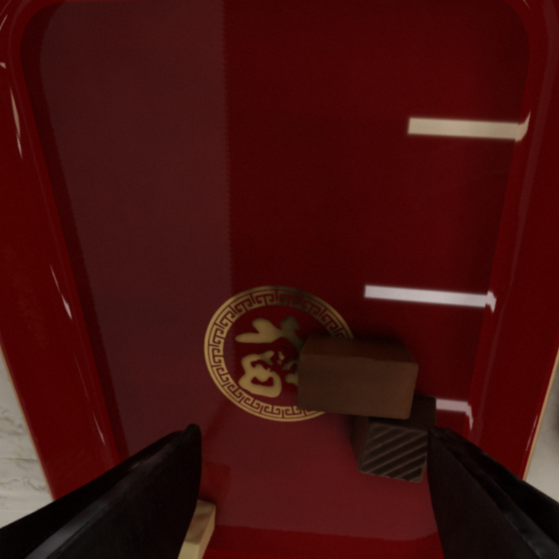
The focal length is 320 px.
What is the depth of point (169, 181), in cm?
10.0
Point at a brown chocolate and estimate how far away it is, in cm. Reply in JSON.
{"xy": [359, 362], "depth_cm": 9.8}
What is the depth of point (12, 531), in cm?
4.2
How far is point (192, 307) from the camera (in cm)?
11.3
